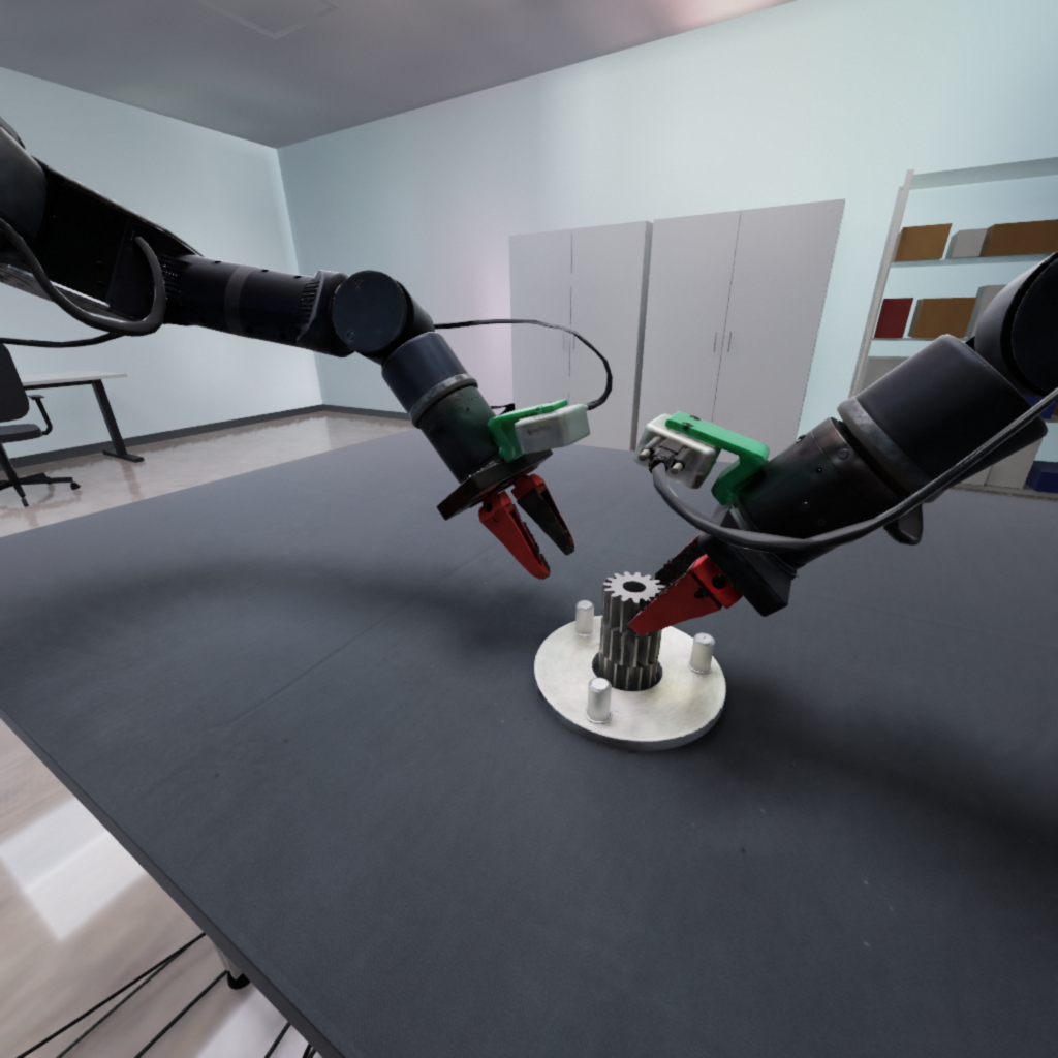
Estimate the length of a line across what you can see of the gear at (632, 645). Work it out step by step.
Physical size ≈ 4.3 cm
Edge pixels: (600, 638), (659, 652)
Size in the image = √((659 − 600)² + (652 − 638)²) = 61 px
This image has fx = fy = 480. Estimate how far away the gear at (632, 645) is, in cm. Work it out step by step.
Depth = focal length × physical size / size in the image = 480 × 4.3 / 61 = 33.8 cm
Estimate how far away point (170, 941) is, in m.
0.971
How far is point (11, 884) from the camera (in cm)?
107.4
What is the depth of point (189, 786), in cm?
27.8
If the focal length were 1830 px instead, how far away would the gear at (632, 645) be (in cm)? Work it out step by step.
Depth = focal length × physical size / size in the image = 1830 × 4.3 / 61 = 129.0 cm
